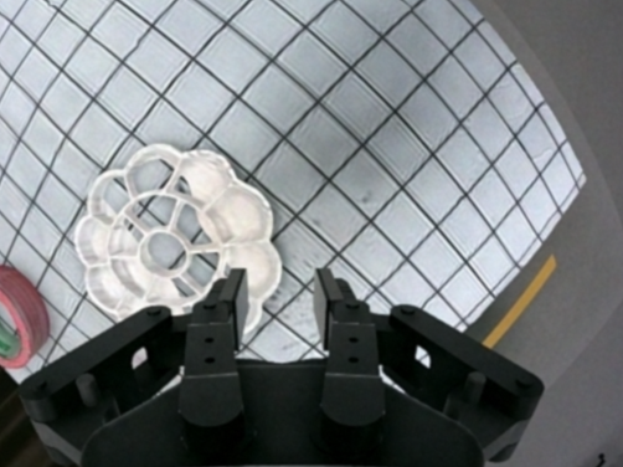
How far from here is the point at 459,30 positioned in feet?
0.810

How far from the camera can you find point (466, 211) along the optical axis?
0.944 feet

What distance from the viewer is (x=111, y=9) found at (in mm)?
214

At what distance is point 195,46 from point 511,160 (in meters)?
0.289

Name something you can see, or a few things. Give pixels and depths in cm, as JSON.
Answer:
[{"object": "white flower-shaped paint palette", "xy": [225, 220], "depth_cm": 27.0}, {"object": "red tape roll", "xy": [29, 318], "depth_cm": 24.3}]

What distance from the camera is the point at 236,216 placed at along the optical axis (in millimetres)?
270

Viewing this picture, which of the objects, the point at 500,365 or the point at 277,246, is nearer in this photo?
the point at 500,365

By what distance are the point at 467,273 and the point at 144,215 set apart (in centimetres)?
29.1

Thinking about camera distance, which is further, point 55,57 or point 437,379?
point 55,57

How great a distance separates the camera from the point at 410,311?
0.357ft

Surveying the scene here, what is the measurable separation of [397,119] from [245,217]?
14.5 cm

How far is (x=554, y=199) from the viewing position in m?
0.295

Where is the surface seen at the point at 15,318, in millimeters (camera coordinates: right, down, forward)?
(-273, 80, 232)

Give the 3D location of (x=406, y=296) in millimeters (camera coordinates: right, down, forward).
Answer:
(86, 56, 302)

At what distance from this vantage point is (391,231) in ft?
0.937

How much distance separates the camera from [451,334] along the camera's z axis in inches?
3.79

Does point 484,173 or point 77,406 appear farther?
point 484,173

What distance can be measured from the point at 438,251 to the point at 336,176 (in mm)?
114
